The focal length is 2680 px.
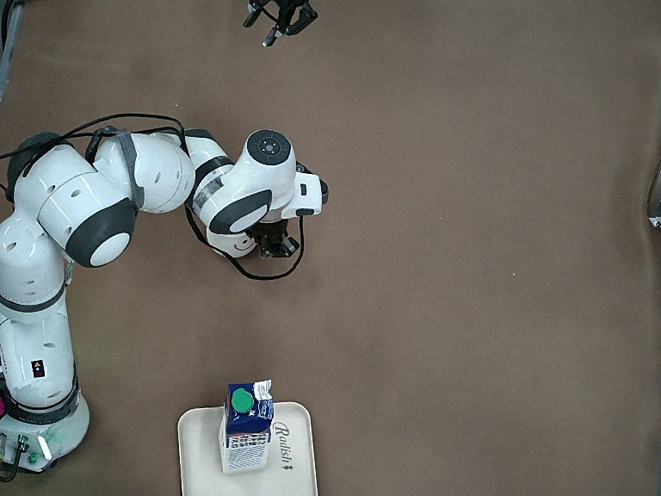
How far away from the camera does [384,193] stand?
465.9 centimetres

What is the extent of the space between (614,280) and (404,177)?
0.407 meters

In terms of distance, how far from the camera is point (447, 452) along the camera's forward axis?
4.430 meters

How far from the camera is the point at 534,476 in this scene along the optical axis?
4.414 meters

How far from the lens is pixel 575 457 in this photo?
4432 mm

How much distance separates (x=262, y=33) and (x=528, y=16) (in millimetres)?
482

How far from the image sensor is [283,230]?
172.22 inches

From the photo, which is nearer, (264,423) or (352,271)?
(264,423)

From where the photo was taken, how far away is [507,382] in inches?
176.89

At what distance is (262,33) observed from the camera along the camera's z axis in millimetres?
4808

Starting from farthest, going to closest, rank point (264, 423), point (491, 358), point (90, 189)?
point (491, 358)
point (264, 423)
point (90, 189)

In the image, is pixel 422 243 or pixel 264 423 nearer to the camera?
pixel 264 423

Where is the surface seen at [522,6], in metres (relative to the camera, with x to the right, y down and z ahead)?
(0.348, -0.436, 4.850)

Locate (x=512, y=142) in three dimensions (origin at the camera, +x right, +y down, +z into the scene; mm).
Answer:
(320, -185, 4714)

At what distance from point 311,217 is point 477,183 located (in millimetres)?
296

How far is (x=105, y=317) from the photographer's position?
4531 millimetres

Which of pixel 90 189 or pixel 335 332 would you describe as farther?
pixel 335 332

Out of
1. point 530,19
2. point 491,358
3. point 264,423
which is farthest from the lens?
point 530,19

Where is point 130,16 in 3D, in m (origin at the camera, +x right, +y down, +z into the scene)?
(-0.359, -0.415, 4.817)

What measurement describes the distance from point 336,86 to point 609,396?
0.754 metres

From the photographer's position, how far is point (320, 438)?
14.552ft

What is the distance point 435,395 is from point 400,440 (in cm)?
10.1

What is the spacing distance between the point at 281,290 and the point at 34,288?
74.0cm
